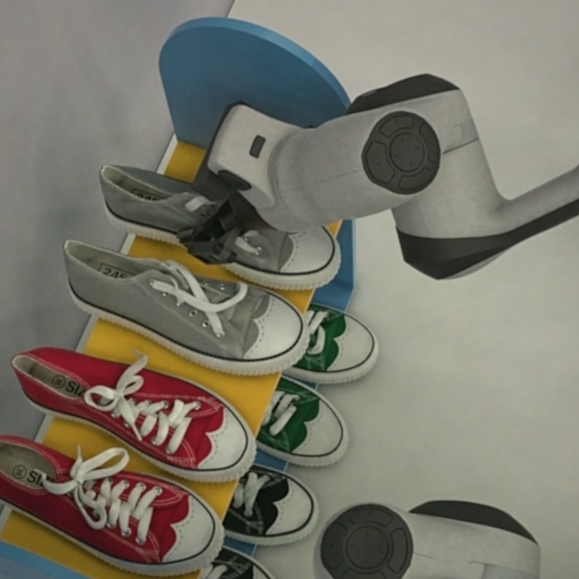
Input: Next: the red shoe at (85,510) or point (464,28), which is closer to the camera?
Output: red shoe at (85,510)
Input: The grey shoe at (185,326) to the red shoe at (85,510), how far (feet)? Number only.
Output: 0.7
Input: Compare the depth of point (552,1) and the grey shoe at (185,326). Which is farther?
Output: point (552,1)
